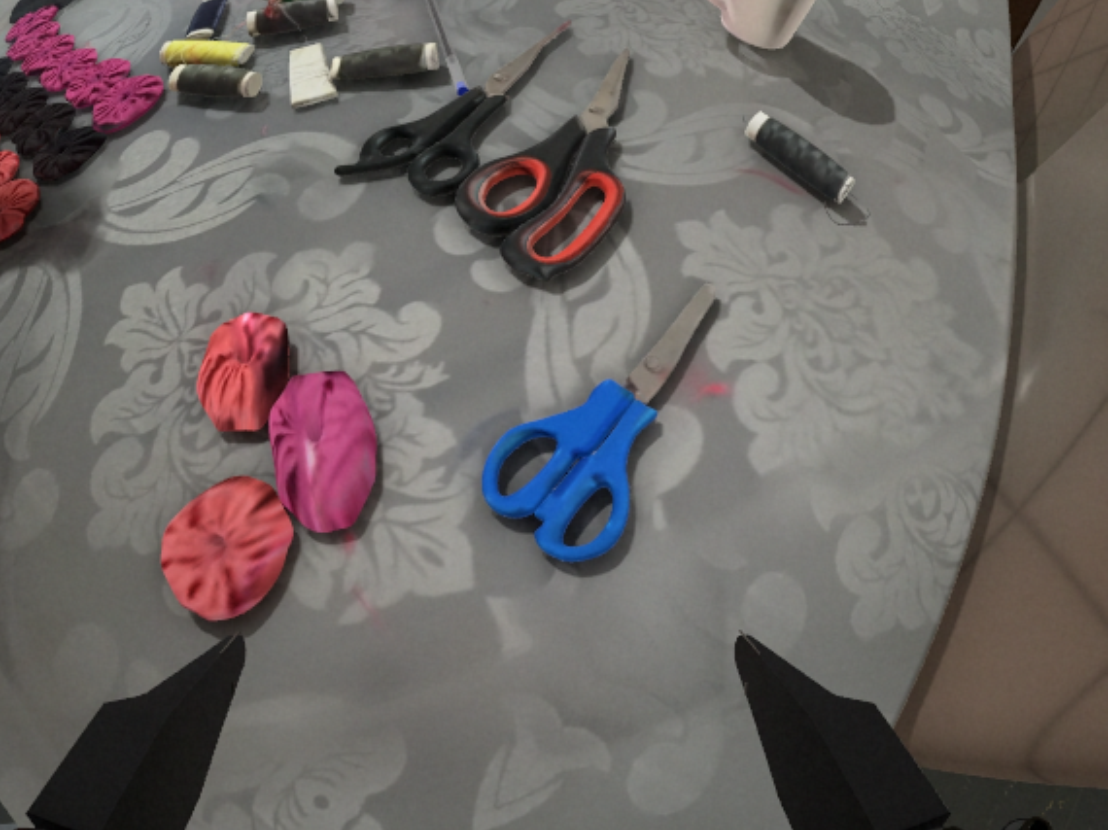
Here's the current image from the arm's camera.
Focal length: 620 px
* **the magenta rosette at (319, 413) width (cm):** 3.7
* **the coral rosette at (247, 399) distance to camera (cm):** 22.0
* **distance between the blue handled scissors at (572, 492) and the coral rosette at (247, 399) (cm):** 12.2
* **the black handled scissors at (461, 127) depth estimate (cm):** 29.3
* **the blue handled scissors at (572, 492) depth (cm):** 20.5
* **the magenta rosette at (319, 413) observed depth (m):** 0.217
